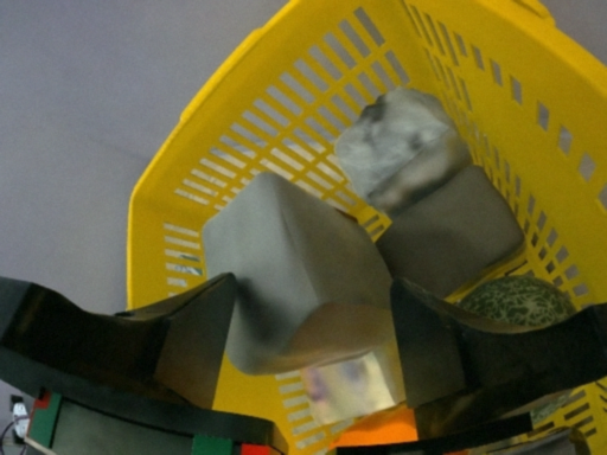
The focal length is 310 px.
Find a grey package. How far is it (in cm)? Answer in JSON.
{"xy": [275, 261], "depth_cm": 14.3}
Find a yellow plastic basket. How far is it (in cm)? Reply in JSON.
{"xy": [521, 39], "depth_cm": 8.1}
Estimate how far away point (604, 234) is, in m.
0.09
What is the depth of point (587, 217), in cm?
10.4
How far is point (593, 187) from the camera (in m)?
0.09
